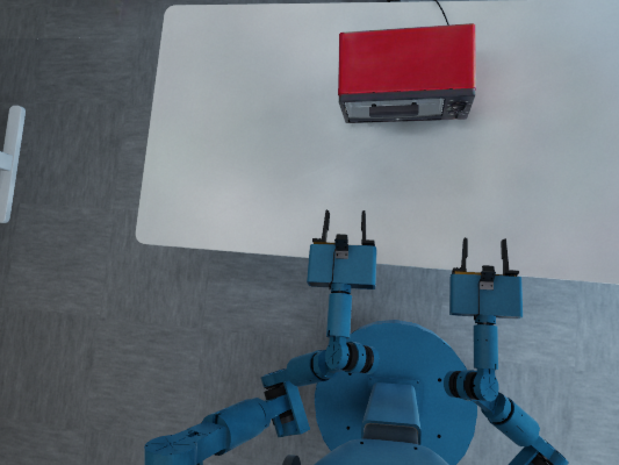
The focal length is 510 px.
[request] The point at (573, 18) — depth in m?
[reply] 1.41 m
[request] How far off is the toaster oven at (383, 87) from whoever took this picture in m?
[reply] 1.27 m
[request] What's the distance to the point at (110, 312) from the camera position in m?
[reply] 2.32 m
